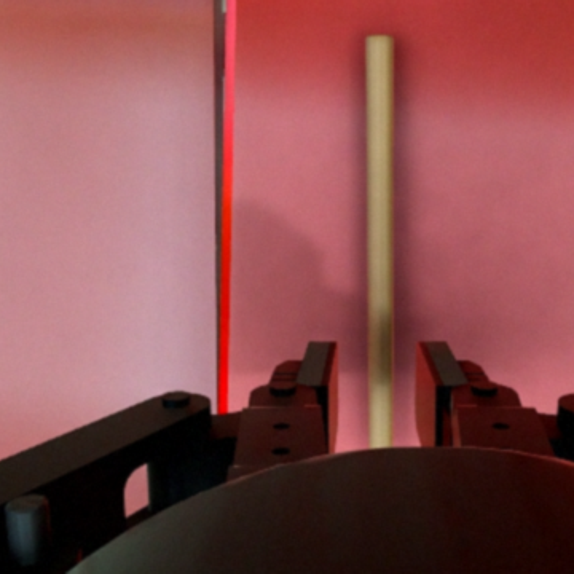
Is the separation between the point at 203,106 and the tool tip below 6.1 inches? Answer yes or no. no
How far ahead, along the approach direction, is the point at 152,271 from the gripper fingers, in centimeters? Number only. 36.3
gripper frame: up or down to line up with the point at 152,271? down
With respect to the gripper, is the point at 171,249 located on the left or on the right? left
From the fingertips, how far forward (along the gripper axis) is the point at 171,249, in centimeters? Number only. 36.3
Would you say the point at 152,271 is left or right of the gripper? left
